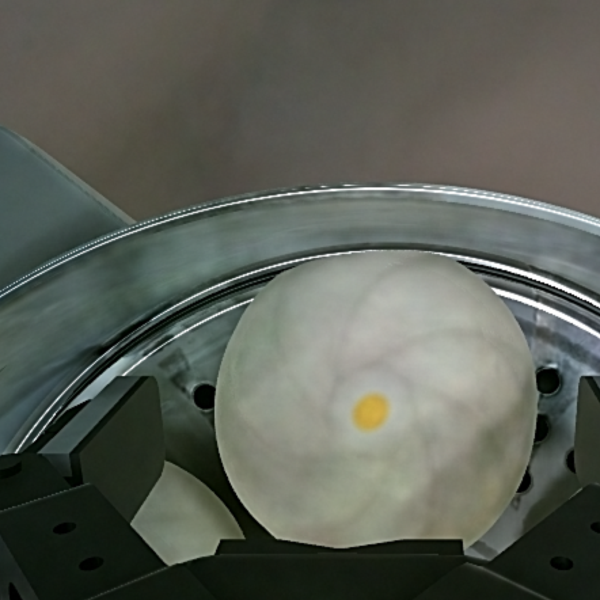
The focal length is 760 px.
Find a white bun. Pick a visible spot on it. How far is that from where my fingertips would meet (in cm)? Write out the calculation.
Where the fingertips would meet: at (370, 407), depth ≈ 16.3 cm
White bun: at (323, 429), depth ≈ 16.5 cm
Ahead = object depth − fingertip depth = 16.5 − 16.3 = 0.2 cm
Right of the fingertips ≈ -1.0 cm
Down from the fingertips ≈ 0.5 cm
Straight-line distance = √(ahead² + right² + down²) = √(0.2² + (-1.0)² + 0.5²) = 1.1 cm
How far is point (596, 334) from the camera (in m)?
0.211
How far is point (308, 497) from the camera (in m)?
0.167
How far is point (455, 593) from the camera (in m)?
0.072
